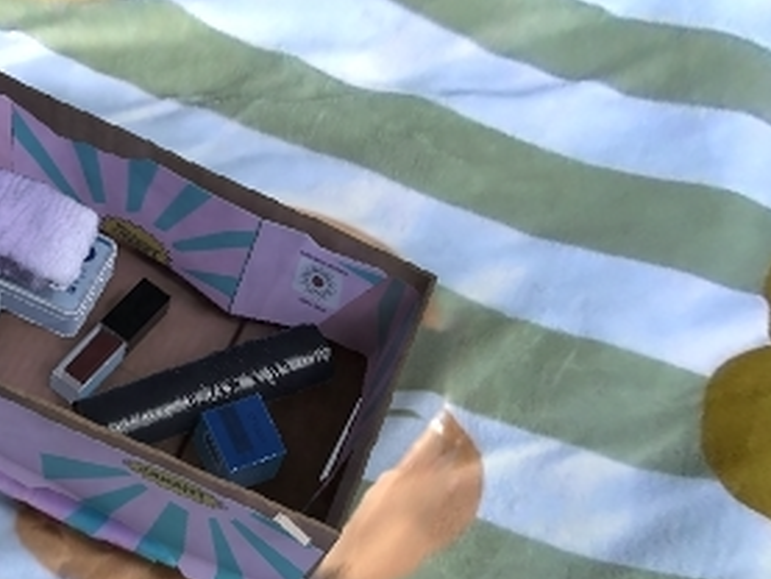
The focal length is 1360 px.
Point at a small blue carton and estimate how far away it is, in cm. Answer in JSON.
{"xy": [260, 449], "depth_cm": 74.4}
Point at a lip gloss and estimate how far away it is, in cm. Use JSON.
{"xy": [70, 371], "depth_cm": 75.5}
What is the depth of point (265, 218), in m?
0.77
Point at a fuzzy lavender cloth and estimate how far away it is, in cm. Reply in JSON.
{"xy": [9, 224], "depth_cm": 74.5}
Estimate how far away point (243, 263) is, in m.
0.79
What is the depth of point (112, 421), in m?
0.74
